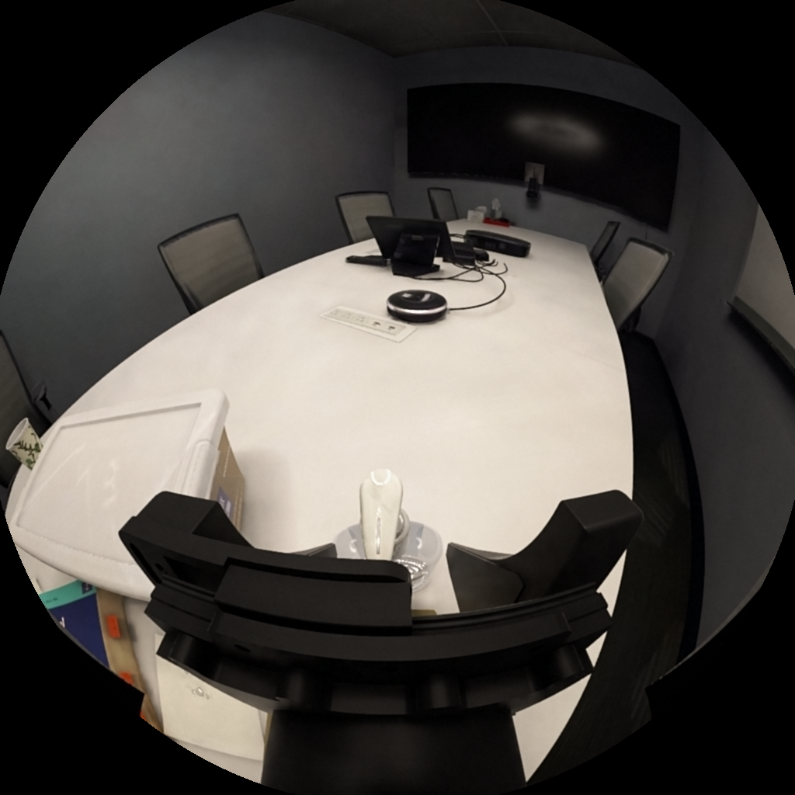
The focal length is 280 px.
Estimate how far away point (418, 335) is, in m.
0.54
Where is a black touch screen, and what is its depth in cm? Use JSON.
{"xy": [426, 238], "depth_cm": 72.0}
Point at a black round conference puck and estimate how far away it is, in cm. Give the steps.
Pixel: (409, 309)
Opposite edges: (386, 306), (446, 306)
Apparent size = 446 - 386 = 60 px
Real size ≈ 13.0 cm
Distance from the camera = focal length × real size / apparent size = 280 × 13.0 / 60 = 60.7 cm
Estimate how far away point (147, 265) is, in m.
1.05
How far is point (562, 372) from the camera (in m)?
0.46
